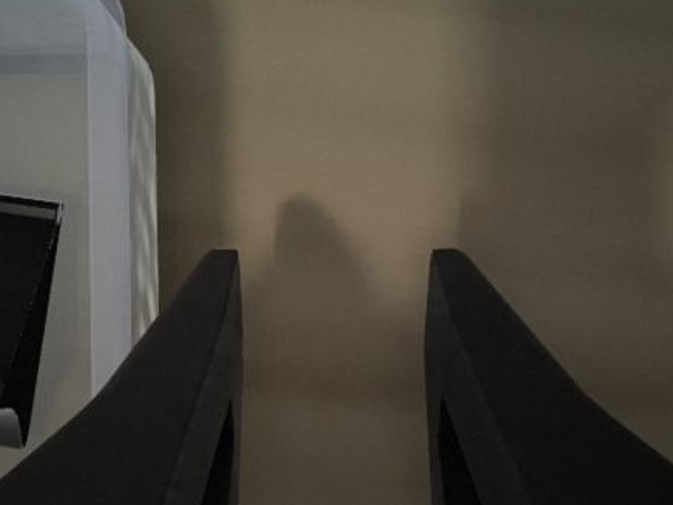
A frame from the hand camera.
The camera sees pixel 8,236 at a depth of 5.6 inches.
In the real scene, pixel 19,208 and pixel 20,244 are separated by 0.2 inches, point to point.
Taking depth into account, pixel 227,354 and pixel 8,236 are 2.0 inches apart.
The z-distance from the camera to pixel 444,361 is 4.1 inches.
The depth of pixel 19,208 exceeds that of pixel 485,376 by 2.1 inches.
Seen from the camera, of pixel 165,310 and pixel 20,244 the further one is pixel 20,244.
